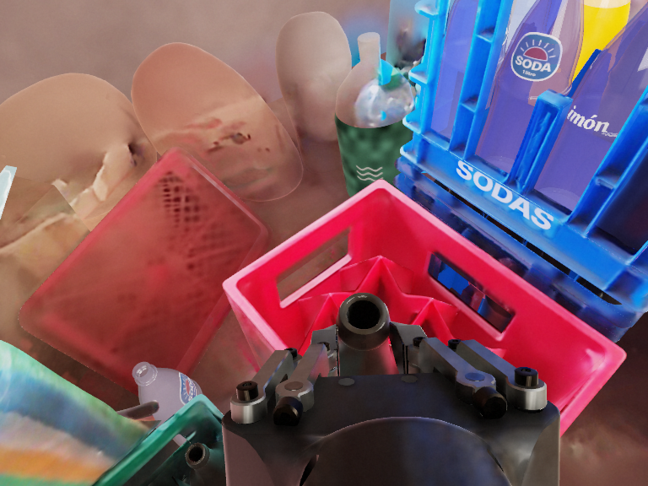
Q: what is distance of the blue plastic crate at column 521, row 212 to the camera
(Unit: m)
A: 0.579
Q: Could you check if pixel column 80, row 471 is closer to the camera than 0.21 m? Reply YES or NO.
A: NO
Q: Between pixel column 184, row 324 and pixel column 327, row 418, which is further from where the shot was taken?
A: pixel column 184, row 324
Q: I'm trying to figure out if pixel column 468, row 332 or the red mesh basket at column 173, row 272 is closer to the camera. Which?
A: pixel column 468, row 332
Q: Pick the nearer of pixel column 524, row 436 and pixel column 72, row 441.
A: pixel column 524, row 436
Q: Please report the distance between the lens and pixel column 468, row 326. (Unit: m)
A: 0.724
